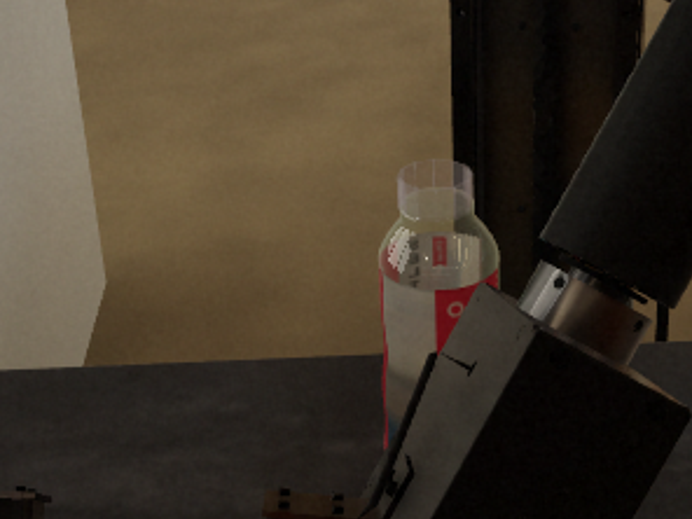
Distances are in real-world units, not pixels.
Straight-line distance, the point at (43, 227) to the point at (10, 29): 0.30 meters.
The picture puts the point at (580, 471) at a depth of 0.38 meters.
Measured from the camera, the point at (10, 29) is 1.99 meters away.
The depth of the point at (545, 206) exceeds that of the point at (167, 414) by 0.31 meters.
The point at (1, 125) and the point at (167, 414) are 1.12 meters apart.
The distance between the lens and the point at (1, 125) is 1.91 meters.
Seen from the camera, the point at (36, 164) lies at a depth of 2.10 meters.
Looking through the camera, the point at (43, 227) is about 2.13 meters away.
